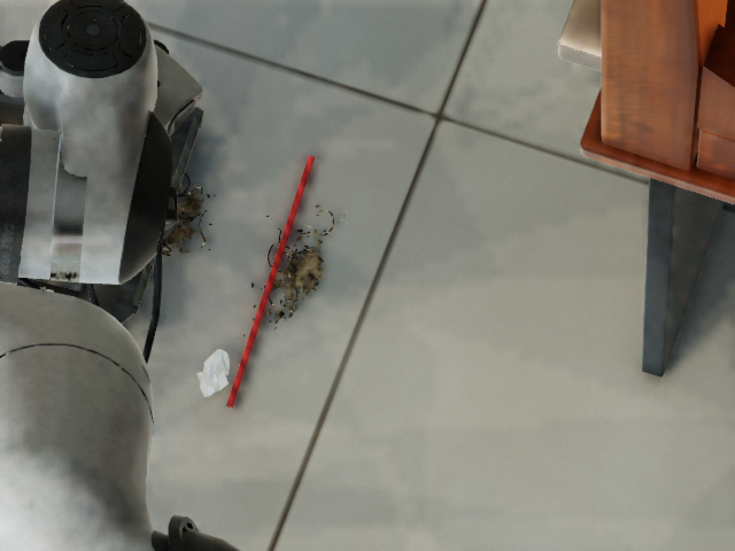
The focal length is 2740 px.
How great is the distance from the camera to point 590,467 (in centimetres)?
207.6

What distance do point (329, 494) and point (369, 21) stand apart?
0.393 m

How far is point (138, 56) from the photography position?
5.672ft

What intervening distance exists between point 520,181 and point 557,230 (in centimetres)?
5.0

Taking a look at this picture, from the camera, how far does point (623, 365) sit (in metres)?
2.101

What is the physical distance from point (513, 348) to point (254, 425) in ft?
0.683

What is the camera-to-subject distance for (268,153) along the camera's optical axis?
2.180m

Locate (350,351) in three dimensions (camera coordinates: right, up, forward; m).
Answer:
(-0.013, -0.059, 2.121)

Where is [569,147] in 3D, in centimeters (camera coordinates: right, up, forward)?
(15.9, 10.1, 216.3)

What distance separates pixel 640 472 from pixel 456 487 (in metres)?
0.139

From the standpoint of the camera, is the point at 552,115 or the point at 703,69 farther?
the point at 552,115

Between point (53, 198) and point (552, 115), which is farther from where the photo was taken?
point (552, 115)

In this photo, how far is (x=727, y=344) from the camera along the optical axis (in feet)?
6.891

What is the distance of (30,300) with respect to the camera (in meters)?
1.566

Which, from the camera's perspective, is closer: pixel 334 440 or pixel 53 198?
pixel 53 198

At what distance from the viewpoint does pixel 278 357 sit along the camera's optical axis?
2.124 meters

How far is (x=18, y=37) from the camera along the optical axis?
2.230m
